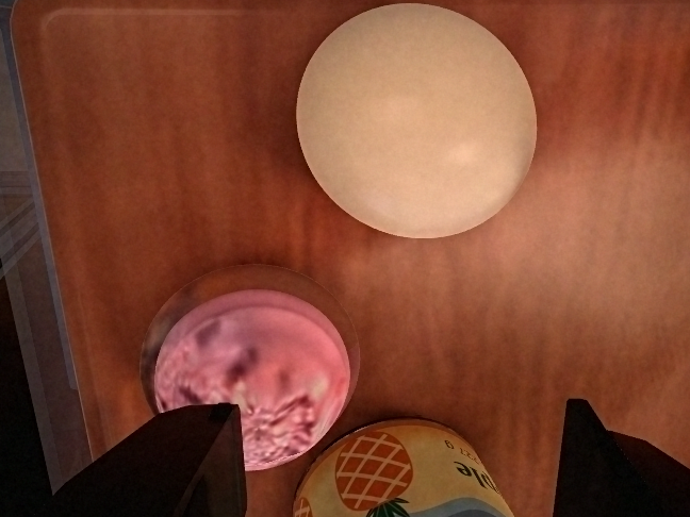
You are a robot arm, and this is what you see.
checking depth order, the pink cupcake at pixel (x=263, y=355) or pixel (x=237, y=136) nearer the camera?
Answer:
The pink cupcake at pixel (x=263, y=355)
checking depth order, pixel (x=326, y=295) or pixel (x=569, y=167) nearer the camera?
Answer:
Pixel (x=326, y=295)
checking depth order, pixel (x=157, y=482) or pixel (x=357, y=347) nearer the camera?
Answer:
Pixel (x=157, y=482)
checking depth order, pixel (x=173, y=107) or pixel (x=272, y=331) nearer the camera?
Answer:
Pixel (x=272, y=331)
